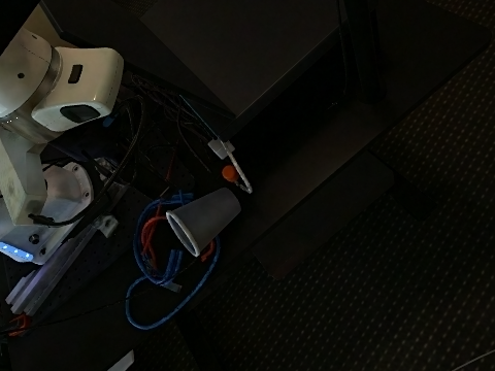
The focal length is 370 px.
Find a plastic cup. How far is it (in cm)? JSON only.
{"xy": [215, 210], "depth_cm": 57.2}
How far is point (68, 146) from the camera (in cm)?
37.6
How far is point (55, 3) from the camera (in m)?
0.407
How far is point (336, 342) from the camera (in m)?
1.122
